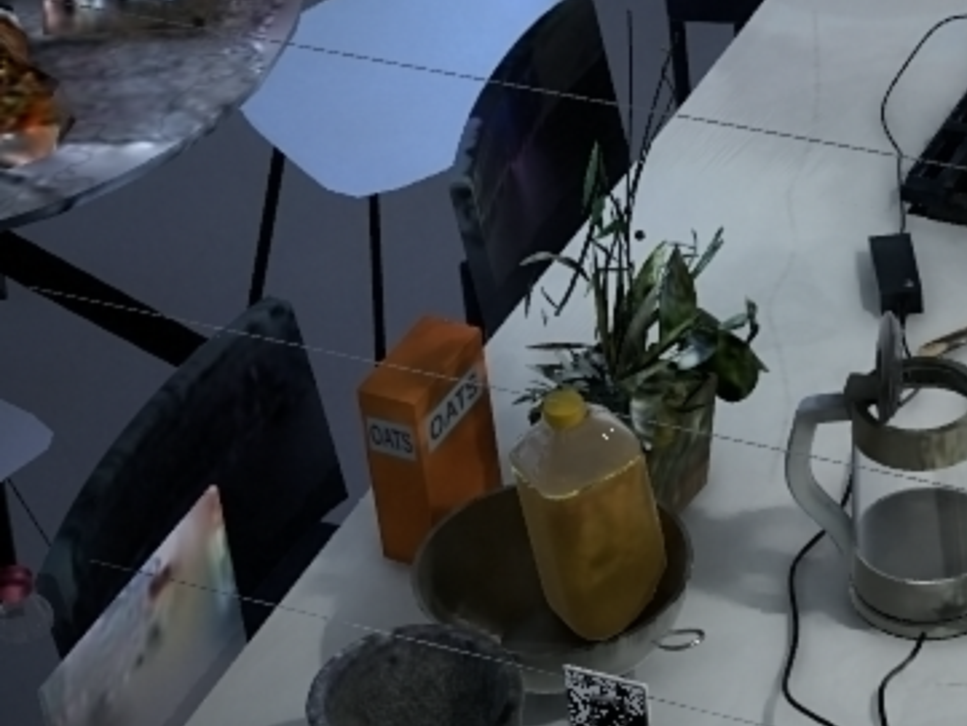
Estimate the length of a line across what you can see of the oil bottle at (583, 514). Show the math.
Actual size ≈ 12.5 cm
Edges: (528, 529), (653, 496)
Apparent size = √((653 − 528)² + (529 − 496)²) = 129 px
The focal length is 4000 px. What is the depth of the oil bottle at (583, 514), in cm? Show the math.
Distance = focal length × actual size ÷ apparent size = 4000 × 12.5 ÷ 129 = 387.6 cm
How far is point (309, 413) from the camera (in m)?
4.39
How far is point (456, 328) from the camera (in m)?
3.97
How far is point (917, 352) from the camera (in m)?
4.21
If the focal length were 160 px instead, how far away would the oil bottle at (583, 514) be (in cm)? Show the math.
Distance = focal length × actual size ÷ apparent size = 160 × 12.5 ÷ 129 = 15.5 cm
